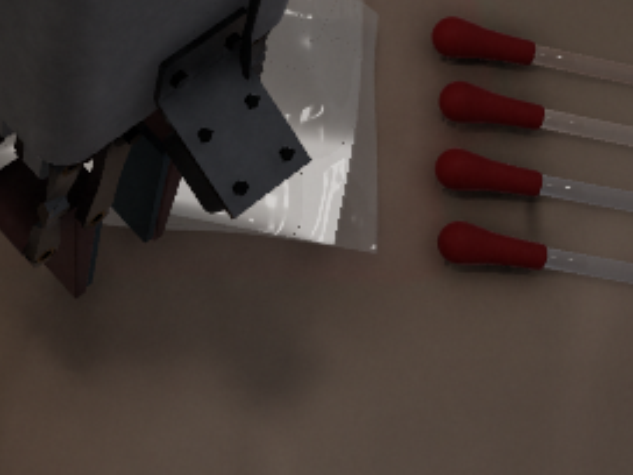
From the lens, the red dropper near <466, 101> is about 0.640 m away.
From the viewpoint of this photo, the point at <63, 8> is 0.378 m away.
Depth comparison of the point at <487, 150> and the point at <131, 52>: the farther is the point at <487, 150>.
The distance between the lens and the point at <82, 119> is 0.424 m.
